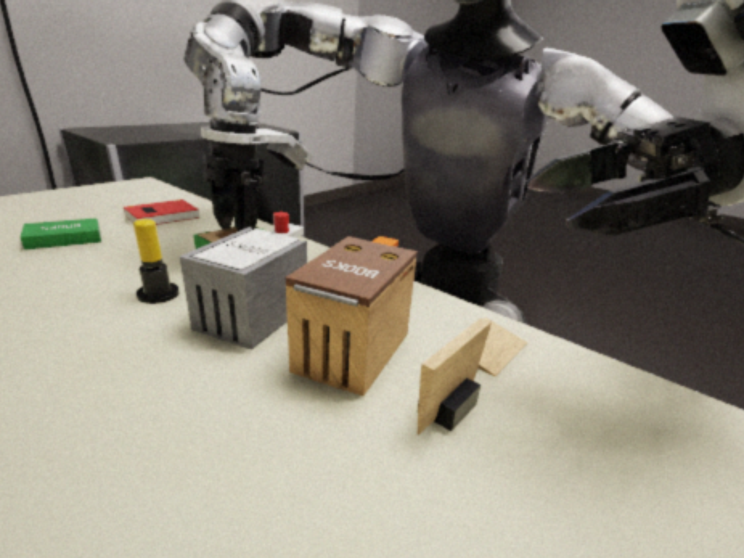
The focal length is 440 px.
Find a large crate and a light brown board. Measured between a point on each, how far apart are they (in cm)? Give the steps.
Large crate: pixel (365, 295), depth: about 34.1 cm
Light brown board: pixel (442, 362), depth: about 31.9 cm
Difference across the image: about 7.5 cm
Depth difference = 34.1 - 31.9 = 2.2 cm
Straight-line distance = sqrt(difference across the image^2 + depth difference^2) = sqrt(7.5^2 + 2.2^2) = 7.8 cm
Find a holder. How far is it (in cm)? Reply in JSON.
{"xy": [155, 295], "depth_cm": 49.5}
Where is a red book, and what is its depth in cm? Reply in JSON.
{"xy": [190, 211], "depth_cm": 73.3}
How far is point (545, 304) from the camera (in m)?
2.30
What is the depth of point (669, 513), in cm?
30.3
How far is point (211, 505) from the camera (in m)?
0.28
